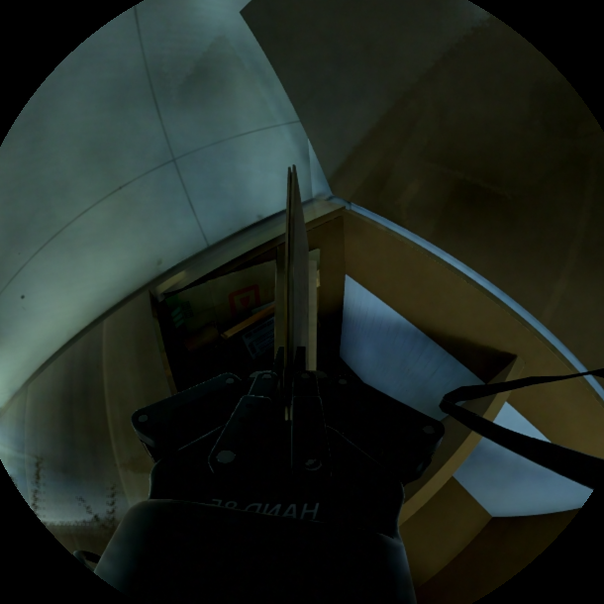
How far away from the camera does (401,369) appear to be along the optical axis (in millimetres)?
555

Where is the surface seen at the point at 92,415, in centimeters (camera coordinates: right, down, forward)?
(-27.4, 14.7, 19.7)

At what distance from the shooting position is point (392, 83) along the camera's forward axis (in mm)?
147

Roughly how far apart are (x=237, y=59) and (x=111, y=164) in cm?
26.0

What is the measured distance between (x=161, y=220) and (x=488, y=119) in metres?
0.46

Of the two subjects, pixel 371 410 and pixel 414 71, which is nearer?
pixel 371 410

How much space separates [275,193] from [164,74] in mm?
317

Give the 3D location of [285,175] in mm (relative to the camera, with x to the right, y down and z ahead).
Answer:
(-34, -253, 429)

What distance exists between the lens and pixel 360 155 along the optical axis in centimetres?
28.5

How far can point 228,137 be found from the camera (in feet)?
1.05

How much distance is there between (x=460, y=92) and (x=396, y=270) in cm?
33.4

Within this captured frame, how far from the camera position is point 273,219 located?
1.486 feet

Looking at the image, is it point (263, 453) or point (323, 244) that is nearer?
point (263, 453)

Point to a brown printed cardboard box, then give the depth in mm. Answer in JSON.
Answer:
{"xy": [287, 321], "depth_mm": 131}

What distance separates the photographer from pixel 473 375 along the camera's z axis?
1.139 ft

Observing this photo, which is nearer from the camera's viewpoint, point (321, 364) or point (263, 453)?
point (263, 453)

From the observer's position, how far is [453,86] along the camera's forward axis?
10.5 cm

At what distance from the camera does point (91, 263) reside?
0.29 meters
